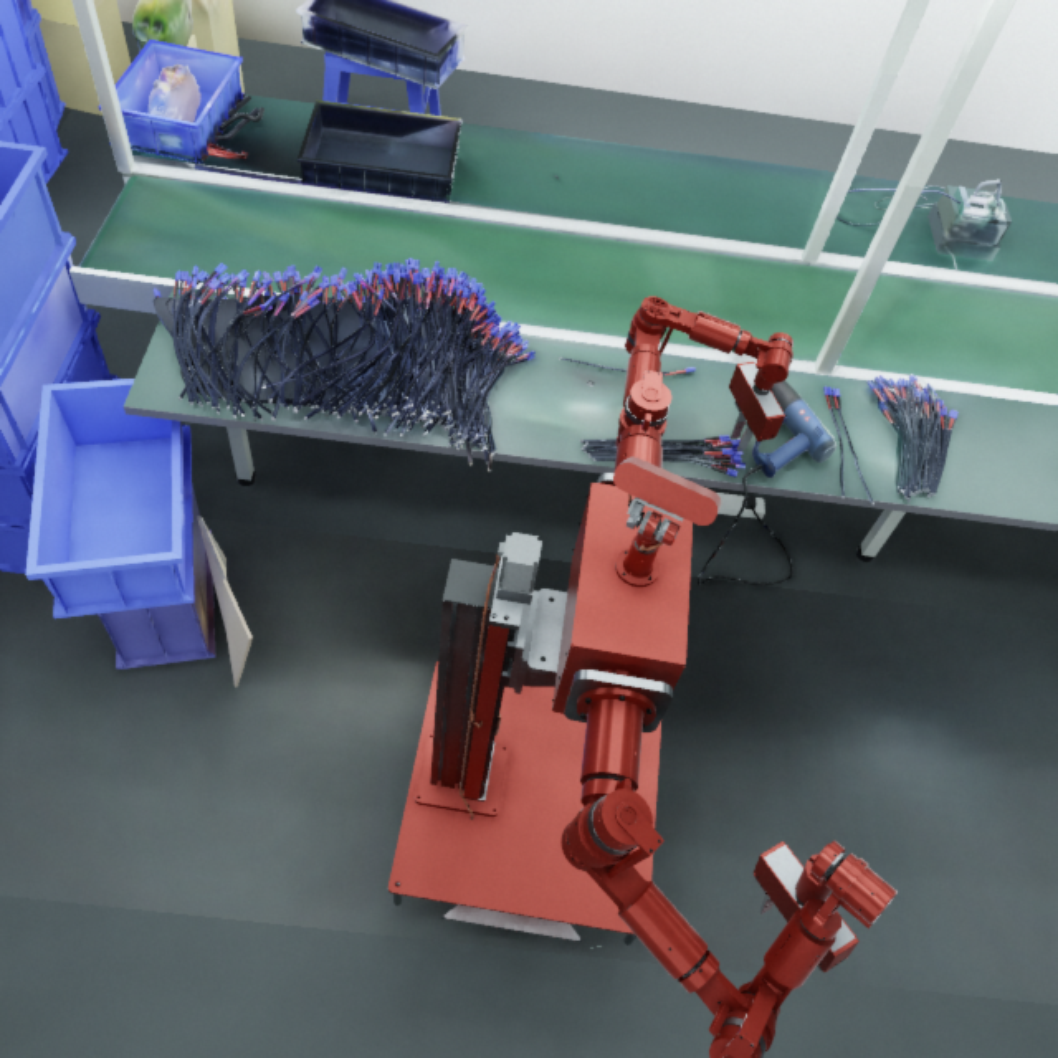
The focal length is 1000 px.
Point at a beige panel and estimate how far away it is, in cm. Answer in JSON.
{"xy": [238, 658], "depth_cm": 244.0}
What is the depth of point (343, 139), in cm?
280.2
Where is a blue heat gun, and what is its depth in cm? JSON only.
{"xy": [814, 437], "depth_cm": 225.9}
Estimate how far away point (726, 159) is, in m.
2.95
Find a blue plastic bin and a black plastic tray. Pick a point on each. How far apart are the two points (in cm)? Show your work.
Blue plastic bin: at (108, 541), depth ≈ 228.5 cm
Black plastic tray: at (349, 142), depth ≈ 279.6 cm
Difference in the image plane ≈ 120.3 cm
Depth difference = 279.6 - 228.5 = 51.1 cm
Total distance = √(difference in the image plane² + depth difference²) = √(120.3² + 51.1²) = 130.7 cm
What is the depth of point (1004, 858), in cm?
258.2
